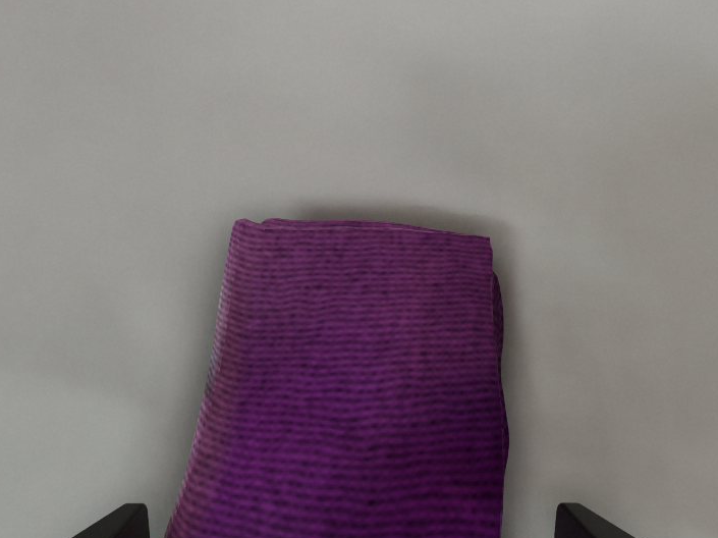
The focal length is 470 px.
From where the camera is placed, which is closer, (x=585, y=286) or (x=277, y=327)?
(x=277, y=327)

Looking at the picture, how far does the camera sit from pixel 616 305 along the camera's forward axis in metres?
0.137

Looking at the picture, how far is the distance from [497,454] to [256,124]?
11.6cm

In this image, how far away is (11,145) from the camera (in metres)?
0.145

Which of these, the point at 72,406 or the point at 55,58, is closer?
the point at 72,406

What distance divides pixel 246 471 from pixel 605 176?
13.1 centimetres

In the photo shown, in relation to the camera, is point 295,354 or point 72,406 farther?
point 72,406

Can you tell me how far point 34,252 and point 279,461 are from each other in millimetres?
99

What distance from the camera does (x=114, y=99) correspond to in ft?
0.490

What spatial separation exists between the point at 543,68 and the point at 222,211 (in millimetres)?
112

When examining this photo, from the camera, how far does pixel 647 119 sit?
15.1 centimetres

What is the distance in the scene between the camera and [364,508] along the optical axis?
0.099 metres

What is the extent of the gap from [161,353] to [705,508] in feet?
0.496

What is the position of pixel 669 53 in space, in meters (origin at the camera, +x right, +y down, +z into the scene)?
(0.101, -0.070, 0.157)

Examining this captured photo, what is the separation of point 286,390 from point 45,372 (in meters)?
0.076

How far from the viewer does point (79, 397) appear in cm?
12.7

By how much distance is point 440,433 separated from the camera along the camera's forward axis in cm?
10.5

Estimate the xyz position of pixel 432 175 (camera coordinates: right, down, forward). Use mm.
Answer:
(22, -28, 145)

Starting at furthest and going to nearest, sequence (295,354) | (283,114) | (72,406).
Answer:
(283,114) → (72,406) → (295,354)

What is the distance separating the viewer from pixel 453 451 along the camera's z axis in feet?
0.342

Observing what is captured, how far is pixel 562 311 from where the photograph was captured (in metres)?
0.136

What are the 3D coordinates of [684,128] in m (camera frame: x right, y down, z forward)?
(0.102, -0.044, 0.151)

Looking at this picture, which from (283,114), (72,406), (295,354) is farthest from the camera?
(283,114)
